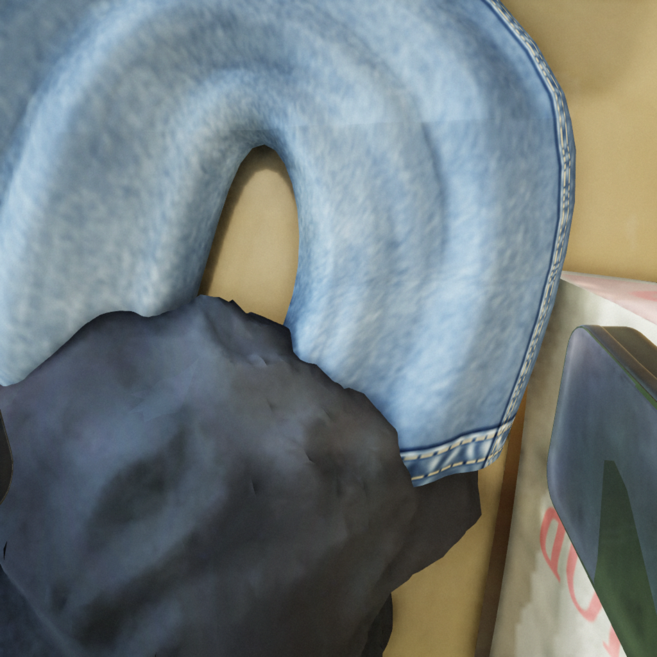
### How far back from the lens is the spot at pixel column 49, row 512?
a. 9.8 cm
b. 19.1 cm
b

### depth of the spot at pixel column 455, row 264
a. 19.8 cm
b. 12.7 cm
a

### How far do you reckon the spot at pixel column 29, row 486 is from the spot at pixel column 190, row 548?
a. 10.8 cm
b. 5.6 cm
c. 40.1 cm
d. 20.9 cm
b

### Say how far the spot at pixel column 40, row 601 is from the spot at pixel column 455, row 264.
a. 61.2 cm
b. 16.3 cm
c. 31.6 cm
b

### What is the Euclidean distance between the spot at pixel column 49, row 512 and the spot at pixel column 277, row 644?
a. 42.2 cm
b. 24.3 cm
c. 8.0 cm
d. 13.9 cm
c

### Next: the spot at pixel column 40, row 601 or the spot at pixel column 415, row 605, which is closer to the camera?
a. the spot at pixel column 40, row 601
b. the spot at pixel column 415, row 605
a

